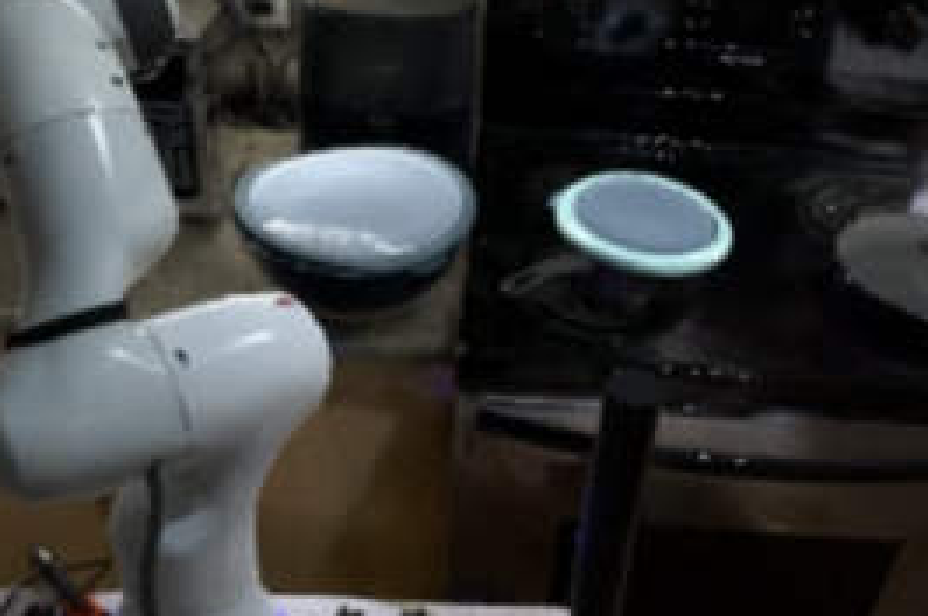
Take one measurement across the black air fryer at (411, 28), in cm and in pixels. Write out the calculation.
Real span: about 24.6 cm
Endpoints: (297, 28), (478, 28)
Span in the image = 478 - 297 = 181 px
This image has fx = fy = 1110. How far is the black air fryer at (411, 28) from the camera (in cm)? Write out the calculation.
Distance from the camera = focal length * real span / span in the image = 1110 * 24.6 / 181 = 150.9 cm
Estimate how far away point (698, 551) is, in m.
1.494
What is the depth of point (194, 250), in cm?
152.2
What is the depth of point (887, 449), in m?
1.372
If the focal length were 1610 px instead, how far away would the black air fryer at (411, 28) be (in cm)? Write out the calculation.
Distance from the camera = focal length * real span / span in the image = 1610 * 24.6 / 181 = 218.8 cm
